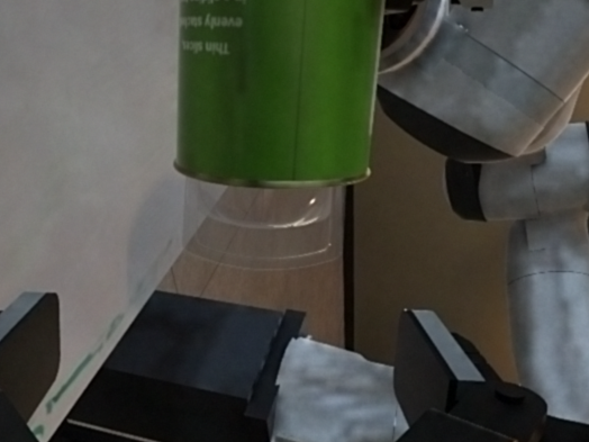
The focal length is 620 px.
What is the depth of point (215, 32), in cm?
17.9
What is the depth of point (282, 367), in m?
0.731
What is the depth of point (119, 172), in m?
0.434
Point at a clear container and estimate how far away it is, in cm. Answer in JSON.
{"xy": [305, 242], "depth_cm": 23.2}
